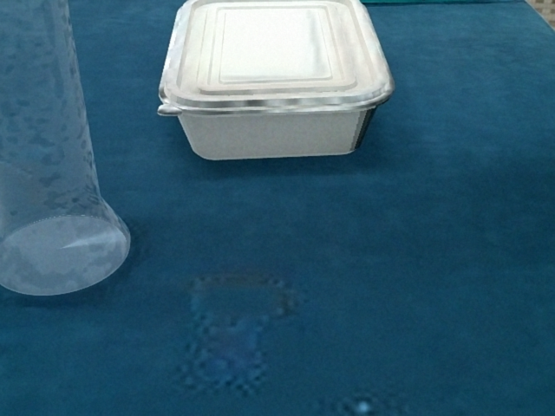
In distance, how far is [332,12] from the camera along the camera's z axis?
527 mm

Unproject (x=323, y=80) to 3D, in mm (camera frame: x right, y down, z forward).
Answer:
(26, -71, 438)

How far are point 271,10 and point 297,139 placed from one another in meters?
0.14

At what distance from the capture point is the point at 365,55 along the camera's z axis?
1.527 feet

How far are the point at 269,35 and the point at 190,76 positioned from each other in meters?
0.07

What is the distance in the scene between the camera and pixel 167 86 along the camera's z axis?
425 millimetres

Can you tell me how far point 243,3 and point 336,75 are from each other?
0.440 feet

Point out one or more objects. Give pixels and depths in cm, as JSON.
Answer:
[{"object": "lidded food box", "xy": [290, 139], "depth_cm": 43.3}]

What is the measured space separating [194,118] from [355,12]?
0.531 ft

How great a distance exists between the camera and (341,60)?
45.8cm

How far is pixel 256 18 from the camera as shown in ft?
1.71

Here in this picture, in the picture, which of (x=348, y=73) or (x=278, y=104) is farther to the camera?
(x=348, y=73)

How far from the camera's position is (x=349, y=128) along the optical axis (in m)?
0.43

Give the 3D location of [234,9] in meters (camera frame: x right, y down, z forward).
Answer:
(-0.030, -0.137, 0.540)

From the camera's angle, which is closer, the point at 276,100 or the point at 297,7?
the point at 276,100

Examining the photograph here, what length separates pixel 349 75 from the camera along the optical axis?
1.440 ft

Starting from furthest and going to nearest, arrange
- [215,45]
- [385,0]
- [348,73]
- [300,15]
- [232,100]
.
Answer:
[385,0] > [300,15] > [215,45] > [348,73] > [232,100]

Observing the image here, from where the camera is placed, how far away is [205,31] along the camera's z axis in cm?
50.0
